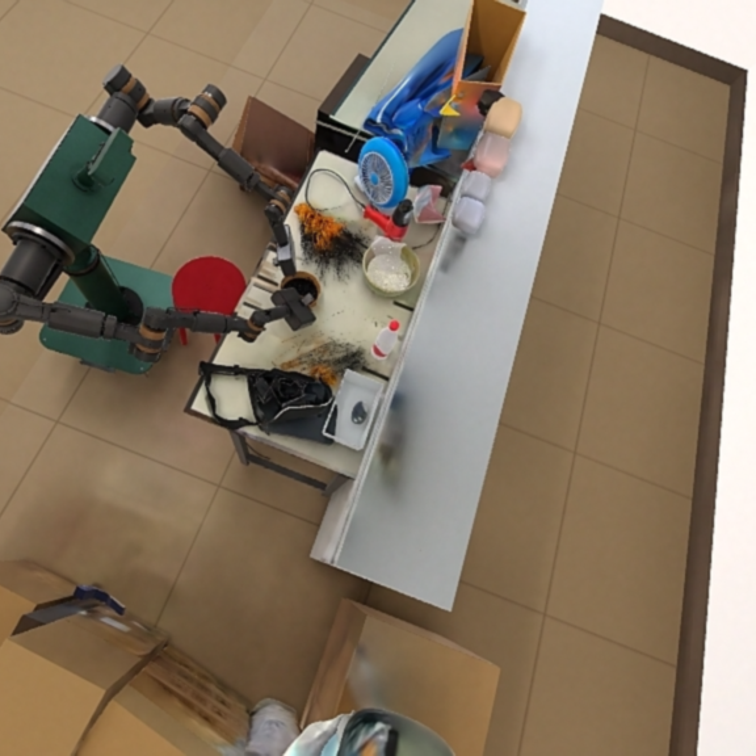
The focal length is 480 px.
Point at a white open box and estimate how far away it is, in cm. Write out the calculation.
Position in the image: (352, 381)
Endpoints: (341, 443), (366, 376)
Size in pixels = √((366 − 341)² + (443 − 376)²) = 72 px
True size ≈ 23.7 cm
Depth = focal length × true size / size in pixels = 480 × 23.7 / 72 = 158.0 cm
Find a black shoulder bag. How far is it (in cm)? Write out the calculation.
Position in the image: (311, 423)
Endpoints: (262, 431), (270, 370)
Size in pixels = √((270 − 262)² + (431 − 370)²) = 62 px
True size ≈ 20.2 cm
Depth = focal length × true size / size in pixels = 480 × 20.2 / 62 = 156.4 cm
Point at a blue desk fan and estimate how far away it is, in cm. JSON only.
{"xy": [393, 184], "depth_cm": 173.0}
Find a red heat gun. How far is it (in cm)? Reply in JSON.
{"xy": [399, 223], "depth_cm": 169.7}
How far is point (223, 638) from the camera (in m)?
2.00
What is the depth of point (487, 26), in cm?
199.1
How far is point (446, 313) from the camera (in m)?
1.53
